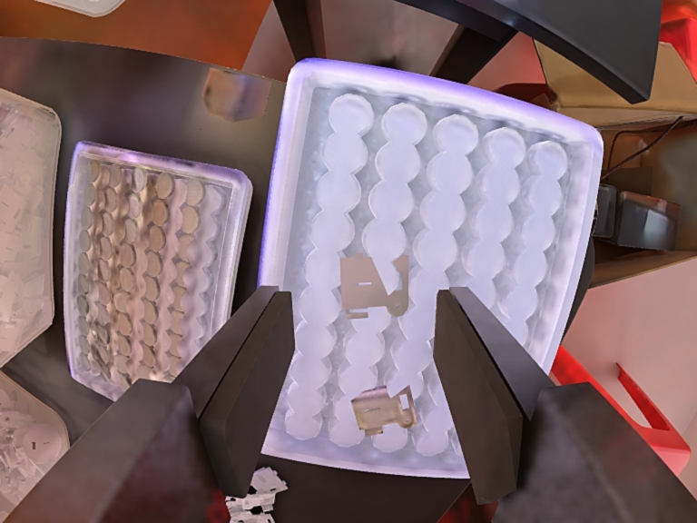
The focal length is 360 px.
The image puts the dark grey box located at [655, 214] at a depth of 33.2 cm.
The camera's distance to the flat plastic plate located at [352, 293] comes out to 10.4 cm.
Relative to the spot at pixel [279, 115], the spot at pixel [276, 501] is further back by 4.2 cm.
Checking the round disc located at [112, 201] against the spot at pixel [474, 252], the farther from the camera turns out to be the round disc located at [112, 201].
Relative to the camera, the spot at pixel [258, 179] sits at a depth of 14.8 cm.
